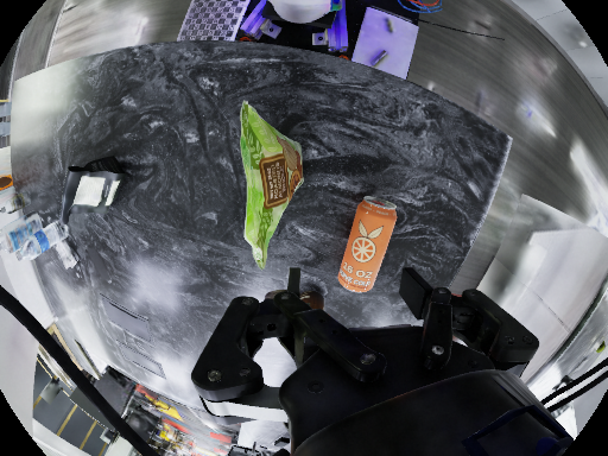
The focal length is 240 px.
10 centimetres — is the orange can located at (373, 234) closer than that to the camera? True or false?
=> false
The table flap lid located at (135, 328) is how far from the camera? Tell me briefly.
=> About 59.6 centimetres from the camera.
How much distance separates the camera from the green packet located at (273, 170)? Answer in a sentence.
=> Its depth is about 25.9 centimetres.
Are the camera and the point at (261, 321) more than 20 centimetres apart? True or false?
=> false
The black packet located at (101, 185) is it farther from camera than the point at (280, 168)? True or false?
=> true
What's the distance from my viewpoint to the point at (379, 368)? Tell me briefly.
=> 6.2 centimetres or so.
